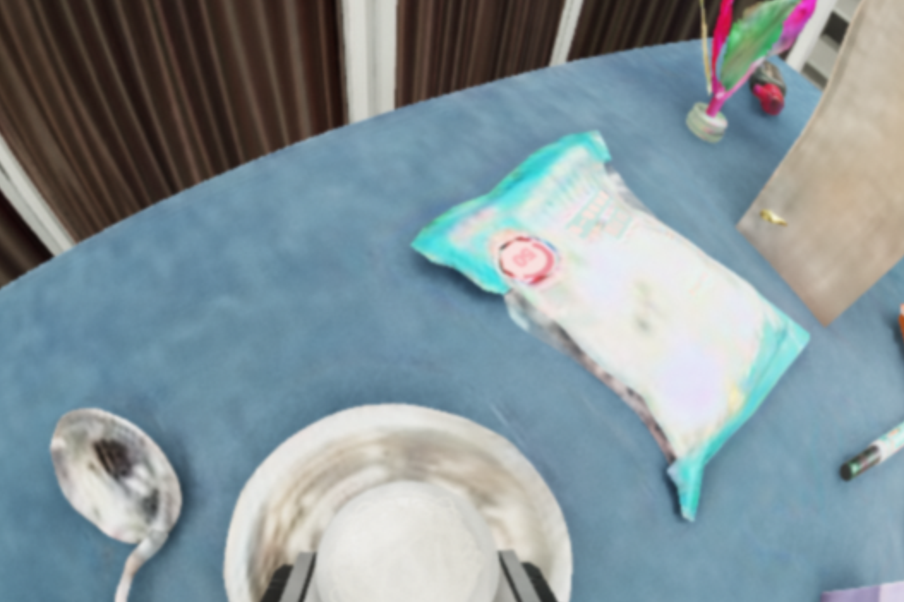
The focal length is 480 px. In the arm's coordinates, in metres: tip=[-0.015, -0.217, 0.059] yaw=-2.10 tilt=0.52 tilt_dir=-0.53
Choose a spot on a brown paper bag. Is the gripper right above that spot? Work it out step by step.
Brown paper bag: at (903, 139)
Where the gripper would land: (404, 577)
Gap right in the picture ~ 0.299 m
Gap up in the picture ~ 0.170 m
Picture right, in the arm's axes = (cos(yaw), sin(yaw)) = (cos(-2.10), sin(-2.10)) = (-0.505, -0.863)
Picture up, in the arm's axes = (-sin(yaw), cos(yaw)) = (0.863, -0.505)
Move = gap right * picture right + gap up * picture up = 0.299 * (-0.505, -0.863) + 0.170 * (0.863, -0.505) = (-0.004, -0.344) m
Target = tip + move = (-0.015, -0.217) + (-0.004, -0.344) = (-0.019, -0.561) m
Length of the move = sqrt((-0.004)**2 + (-0.344)**2) = 0.344 m
Lined up (within 0.02 m)? 0.344 >= 0.02, so no
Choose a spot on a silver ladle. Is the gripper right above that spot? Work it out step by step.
Silver ladle: at (119, 479)
Where the gripper would land: (404, 577)
Gap right in the picture ~ -0.146 m
Gap up in the picture ~ 0.035 m
Picture right, in the arm's axes = (cos(yaw), sin(yaw)) = (cos(-2.10), sin(-2.10)) = (-0.505, -0.863)
Picture up, in the arm's axes = (-sin(yaw), cos(yaw)) = (0.863, -0.505)
Move = gap right * picture right + gap up * picture up = -0.146 * (-0.505, -0.863) + 0.035 * (0.863, -0.505) = (0.104, 0.108) m
Target = tip + move = (-0.015, -0.217) + (0.104, 0.108) = (0.089, -0.109) m
Length of the move = sqrt(0.104**2 + 0.108**2) = 0.150 m
Lined up (within 0.02 m)? 0.150 >= 0.02, so no
